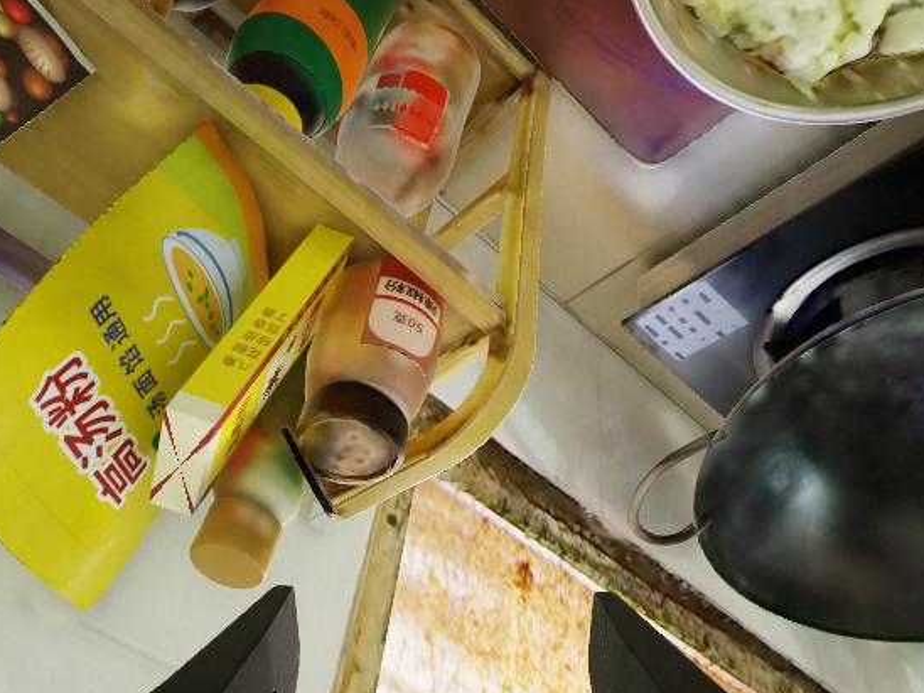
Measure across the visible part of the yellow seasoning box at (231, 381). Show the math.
True size ≈ 14.9 cm
Edges: (151, 503), (333, 229)
Apparent size = √((333 − 151)² + (503 − 229)²) = 329 px
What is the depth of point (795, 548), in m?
0.601
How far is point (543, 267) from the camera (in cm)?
71.6
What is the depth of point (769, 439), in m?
0.570
